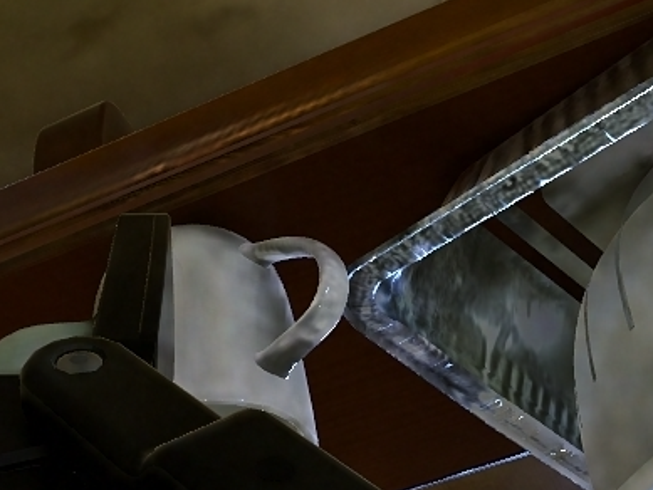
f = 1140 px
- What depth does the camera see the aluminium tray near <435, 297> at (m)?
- 0.458 m
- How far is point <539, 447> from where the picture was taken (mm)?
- 505 mm
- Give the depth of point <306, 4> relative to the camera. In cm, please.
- 58.4 cm
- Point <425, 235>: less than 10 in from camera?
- no
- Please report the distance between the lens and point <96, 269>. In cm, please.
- 47.2 cm
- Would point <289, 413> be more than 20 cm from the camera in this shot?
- yes
